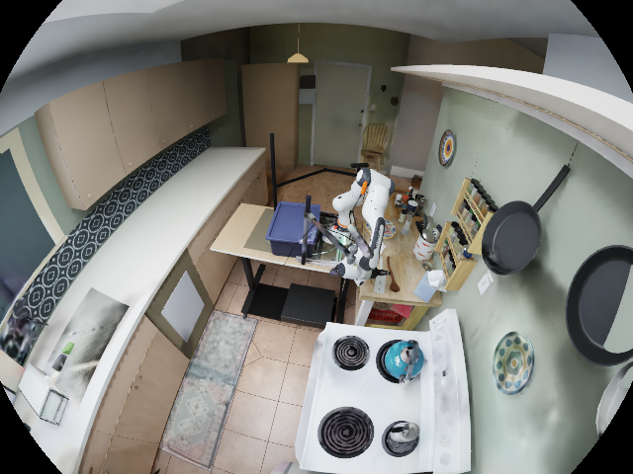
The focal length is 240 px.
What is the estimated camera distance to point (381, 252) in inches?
64.47

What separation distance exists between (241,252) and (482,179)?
1585 millimetres

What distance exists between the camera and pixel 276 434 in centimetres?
138.8

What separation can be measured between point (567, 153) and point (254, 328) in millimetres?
2447

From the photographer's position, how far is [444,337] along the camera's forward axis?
93.2 centimetres

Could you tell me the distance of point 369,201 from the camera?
3.676 feet

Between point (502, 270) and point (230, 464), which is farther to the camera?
point (230, 464)

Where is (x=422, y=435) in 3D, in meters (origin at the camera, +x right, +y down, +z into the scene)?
(0.482, 0.904, 0.744)

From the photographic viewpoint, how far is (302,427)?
0.841m

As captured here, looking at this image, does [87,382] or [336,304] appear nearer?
[87,382]

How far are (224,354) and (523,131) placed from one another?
8.364 ft

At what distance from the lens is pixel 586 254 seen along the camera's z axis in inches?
14.24

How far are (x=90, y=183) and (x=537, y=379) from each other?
240.2cm

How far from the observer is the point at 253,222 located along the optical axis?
190.4 centimetres

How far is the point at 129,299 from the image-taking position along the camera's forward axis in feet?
3.784

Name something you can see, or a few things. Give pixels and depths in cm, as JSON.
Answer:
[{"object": "blue tissue box", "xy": [423, 292], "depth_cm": 131.0}, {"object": "white container", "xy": [423, 246], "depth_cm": 151.1}, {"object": "hanging frying pan", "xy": [513, 240], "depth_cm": 65.2}, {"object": "shiny metal kitchenware", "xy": [406, 434], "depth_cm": 66.9}, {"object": "wooden spice shelf", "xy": [465, 265], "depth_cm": 102.7}, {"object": "blue kettle", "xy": [397, 366], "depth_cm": 94.0}]

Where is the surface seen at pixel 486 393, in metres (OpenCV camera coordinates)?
(0.705, 0.652, 0.667)
